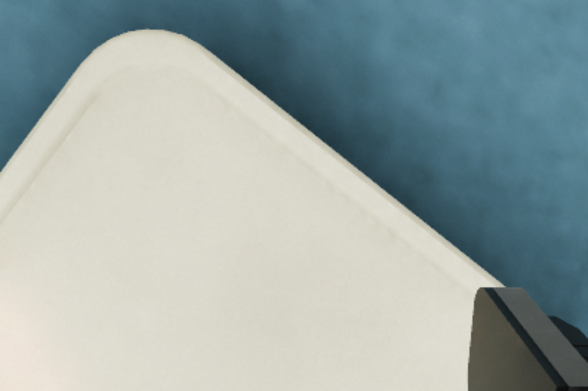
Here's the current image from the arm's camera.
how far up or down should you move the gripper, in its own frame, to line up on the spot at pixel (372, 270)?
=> down by 0.8 in
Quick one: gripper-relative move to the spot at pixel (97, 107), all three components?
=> left by 1.3 in, then up by 1.0 in, then forward by 2.9 in
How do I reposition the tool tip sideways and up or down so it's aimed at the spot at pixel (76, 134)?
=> left by 1.5 in, then up by 0.7 in
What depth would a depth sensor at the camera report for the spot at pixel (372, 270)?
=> 9.1 in
